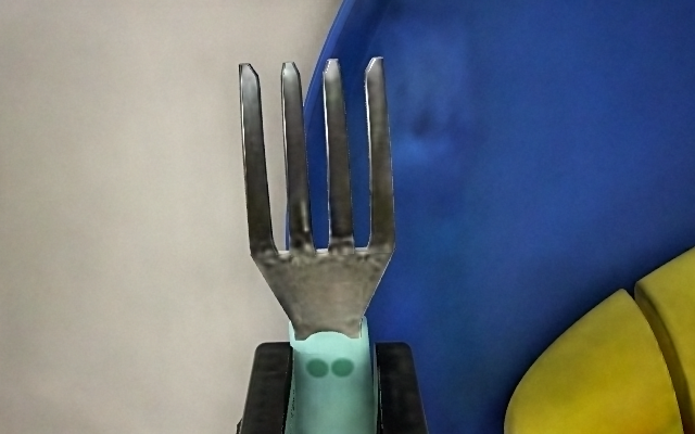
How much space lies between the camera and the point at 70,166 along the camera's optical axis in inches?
6.14

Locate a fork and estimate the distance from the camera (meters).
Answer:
[304, 283], 0.098 meters

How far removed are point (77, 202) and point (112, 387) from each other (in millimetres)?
60

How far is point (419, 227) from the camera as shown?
158mm

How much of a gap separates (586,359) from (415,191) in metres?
0.062

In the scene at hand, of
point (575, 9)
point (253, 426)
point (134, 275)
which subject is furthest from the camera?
point (134, 275)

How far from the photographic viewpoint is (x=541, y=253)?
6.30 inches

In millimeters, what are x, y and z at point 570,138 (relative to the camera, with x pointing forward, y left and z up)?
(149, -56, 20)

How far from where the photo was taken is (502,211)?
0.156 metres

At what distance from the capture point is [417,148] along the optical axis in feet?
0.493

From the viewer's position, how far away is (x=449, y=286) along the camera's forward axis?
0.164 meters

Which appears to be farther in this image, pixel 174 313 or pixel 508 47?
pixel 174 313

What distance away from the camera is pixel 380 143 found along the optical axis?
8.9 centimetres

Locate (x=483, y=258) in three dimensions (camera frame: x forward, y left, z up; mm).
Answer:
(161, -37, -11)

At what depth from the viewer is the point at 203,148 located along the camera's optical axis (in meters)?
0.154

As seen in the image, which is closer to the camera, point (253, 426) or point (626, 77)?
point (253, 426)

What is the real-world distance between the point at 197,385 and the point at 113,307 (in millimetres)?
34

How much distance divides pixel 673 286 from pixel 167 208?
0.132 m
